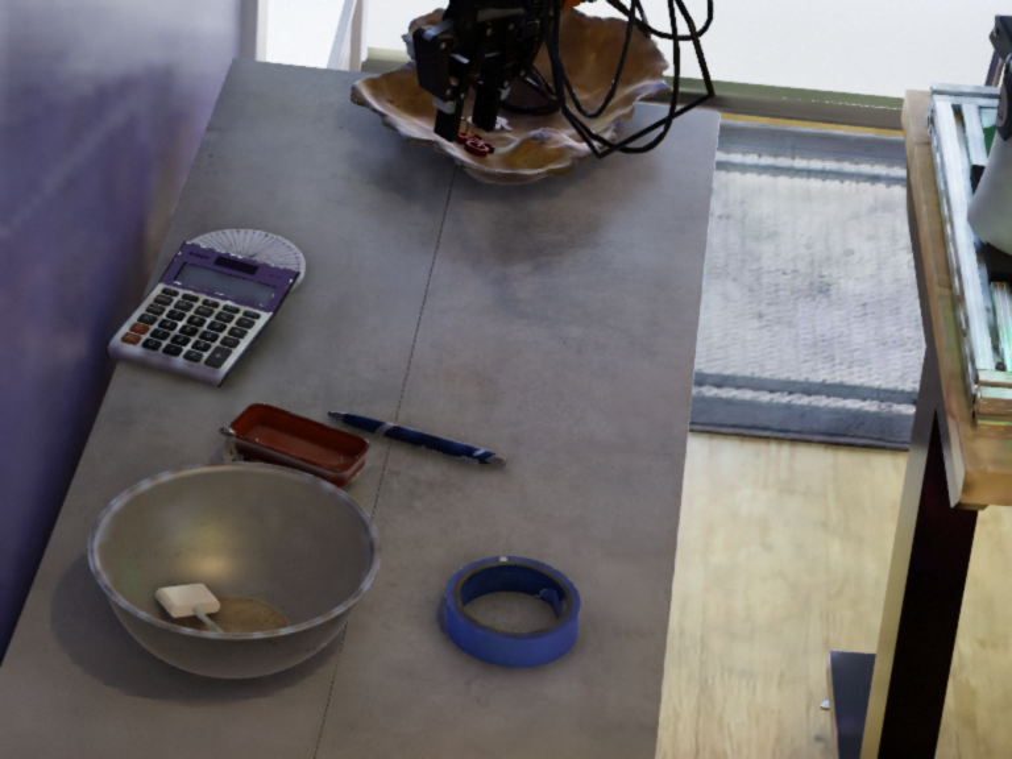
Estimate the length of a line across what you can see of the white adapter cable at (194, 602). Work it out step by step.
Actual span: about 4.3 cm
Edges: (158, 590), (217, 611)
Span in the image = sqrt((217 - 158)^2 + (611 - 590)^2) = 63 px
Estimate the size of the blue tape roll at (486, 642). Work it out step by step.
Actual span: about 9.3 cm
Edges: (445, 607), (579, 616)
Span in the image = sqrt((579 - 445)^2 + (616 - 607)^2) = 134 px
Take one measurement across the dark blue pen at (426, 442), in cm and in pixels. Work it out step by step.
Actual span: about 14.4 cm
Edges: (328, 415), (505, 465)
Span in the image = sqrt((505 - 328)^2 + (465 - 415)^2) = 184 px
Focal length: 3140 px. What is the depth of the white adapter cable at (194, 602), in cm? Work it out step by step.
Distance = focal length * actual span / span in the image = 3140 * 4.3 / 63 = 214.3 cm
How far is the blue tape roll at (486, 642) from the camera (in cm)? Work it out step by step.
Distance = focal length * actual span / span in the image = 3140 * 9.3 / 134 = 217.9 cm
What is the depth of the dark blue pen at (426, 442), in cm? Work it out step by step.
Distance = focal length * actual span / span in the image = 3140 * 14.4 / 184 = 245.7 cm
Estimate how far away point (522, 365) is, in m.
2.469
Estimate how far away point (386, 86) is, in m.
2.741
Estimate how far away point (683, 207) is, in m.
2.688
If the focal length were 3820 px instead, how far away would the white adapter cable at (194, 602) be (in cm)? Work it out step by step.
Distance = focal length * actual span / span in the image = 3820 * 4.3 / 63 = 260.7 cm
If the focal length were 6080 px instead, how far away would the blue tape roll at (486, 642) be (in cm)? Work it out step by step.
Distance = focal length * actual span / span in the image = 6080 * 9.3 / 134 = 422.0 cm
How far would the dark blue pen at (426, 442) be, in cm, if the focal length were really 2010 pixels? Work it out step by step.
Distance = focal length * actual span / span in the image = 2010 * 14.4 / 184 = 157.3 cm
